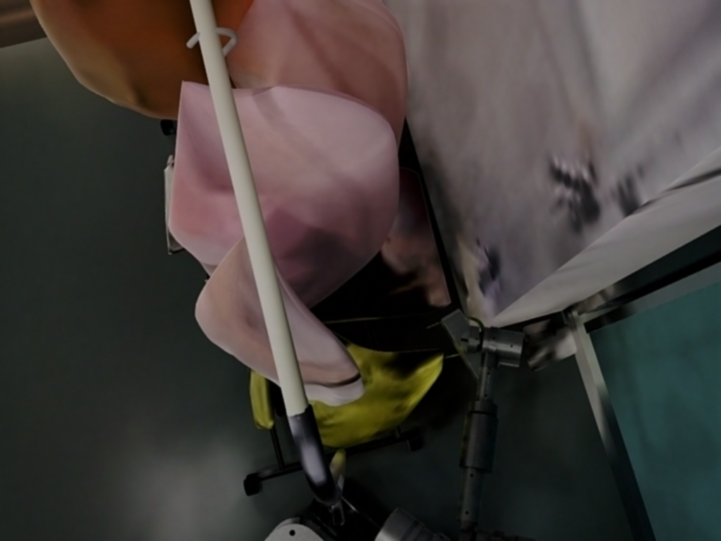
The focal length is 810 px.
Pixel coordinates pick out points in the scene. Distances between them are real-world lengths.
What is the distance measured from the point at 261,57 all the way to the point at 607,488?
1.535m

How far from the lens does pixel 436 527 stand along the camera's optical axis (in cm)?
208.1

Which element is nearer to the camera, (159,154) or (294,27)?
(294,27)

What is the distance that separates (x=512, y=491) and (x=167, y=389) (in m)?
0.943

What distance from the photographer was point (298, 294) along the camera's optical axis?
1.492 meters

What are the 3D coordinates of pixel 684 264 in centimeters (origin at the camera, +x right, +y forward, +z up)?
(58.1, 145.1, 1.1)

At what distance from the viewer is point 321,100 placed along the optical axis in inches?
31.79

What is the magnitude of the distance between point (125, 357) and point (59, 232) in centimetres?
39.5

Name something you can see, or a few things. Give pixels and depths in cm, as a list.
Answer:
- metal clothes rack (286,365): 63.0 cm

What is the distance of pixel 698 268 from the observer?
162.7 cm

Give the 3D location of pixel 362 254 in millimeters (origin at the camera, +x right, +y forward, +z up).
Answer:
(4, 1298, 25)

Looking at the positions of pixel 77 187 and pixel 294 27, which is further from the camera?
pixel 77 187

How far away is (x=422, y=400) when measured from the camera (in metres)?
2.144

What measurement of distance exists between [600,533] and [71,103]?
1.853 meters

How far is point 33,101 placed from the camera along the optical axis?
2.286 meters

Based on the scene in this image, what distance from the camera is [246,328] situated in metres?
1.043

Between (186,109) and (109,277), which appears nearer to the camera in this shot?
(186,109)

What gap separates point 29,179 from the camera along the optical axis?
2.242 metres
